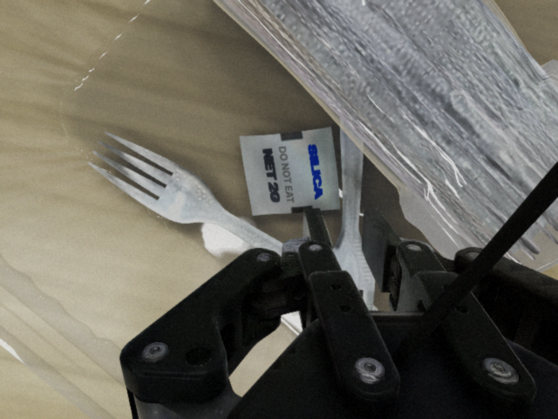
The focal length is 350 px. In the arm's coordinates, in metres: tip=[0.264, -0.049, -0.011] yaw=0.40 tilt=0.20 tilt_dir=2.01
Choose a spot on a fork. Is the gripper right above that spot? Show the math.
Fork: at (198, 201)
Spot straight below the gripper: (338, 225)
Gap right in the image ≈ -0.069 m
Gap up in the image ≈ 0.013 m
Image right, in the arm's axes = (cos(yaw), sin(yaw)) = (cos(0.40), sin(0.40)) = (0.921, 0.389)
Image up, in the arm's axes = (-sin(yaw), cos(yaw)) = (-0.389, 0.921)
Move = gap right * image right + gap up * image up = -0.069 * (0.921, 0.389) + 0.013 * (-0.389, 0.921) = (-0.069, -0.015) m
Goal = tip + move = (0.264, -0.049) + (-0.069, -0.015) = (0.195, -0.064) m
Length of the move = sqrt((-0.069)^2 + (-0.015)^2) = 0.071 m
Lined up (within 0.02 m)? 0.071 >= 0.02, so no
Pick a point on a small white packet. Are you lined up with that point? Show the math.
Small white packet: at (309, 167)
Spot straight below the gripper: (338, 225)
Gap right in the image ≈ -0.016 m
Gap up in the image ≈ 0.029 m
Image right, in the arm's axes = (cos(yaw), sin(yaw)) = (cos(0.40), sin(0.40)) = (0.921, 0.389)
Image up, in the arm's axes = (-sin(yaw), cos(yaw)) = (-0.389, 0.921)
Move = gap right * image right + gap up * image up = -0.016 * (0.921, 0.389) + 0.029 * (-0.389, 0.921) = (-0.026, 0.020) m
Goal = tip + move = (0.264, -0.049) + (-0.026, 0.020) = (0.238, -0.029) m
Length of the move = sqrt((-0.026)^2 + 0.020^2) = 0.033 m
Lined up (within 0.02 m)? 0.033 >= 0.02, so no
